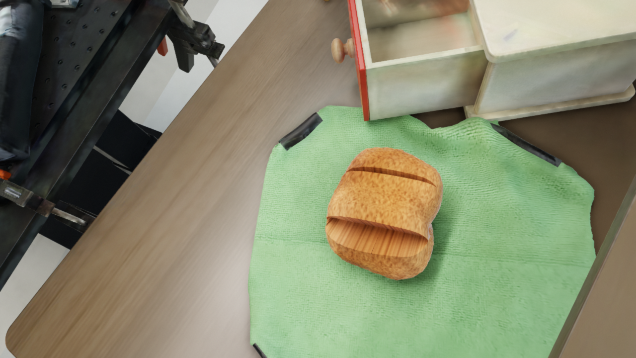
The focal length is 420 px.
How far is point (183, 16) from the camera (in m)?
0.501
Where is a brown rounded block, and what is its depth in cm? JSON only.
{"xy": [403, 192], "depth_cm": 32.8}
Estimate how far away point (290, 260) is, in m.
0.394
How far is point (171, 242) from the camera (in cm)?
42.4
